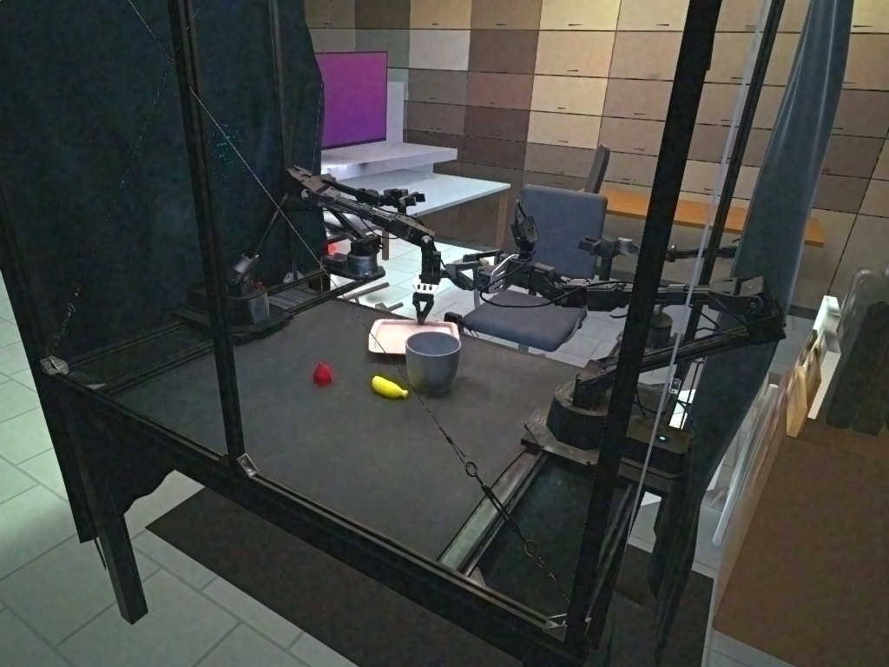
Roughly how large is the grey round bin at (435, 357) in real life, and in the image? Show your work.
Real span ≈ 14.9 cm
Edge pixels: (433, 331), (433, 394)
Span in pixels = 394 - 331 = 63 px
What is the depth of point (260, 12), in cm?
149.5
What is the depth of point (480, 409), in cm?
117.2
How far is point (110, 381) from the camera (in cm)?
119.9
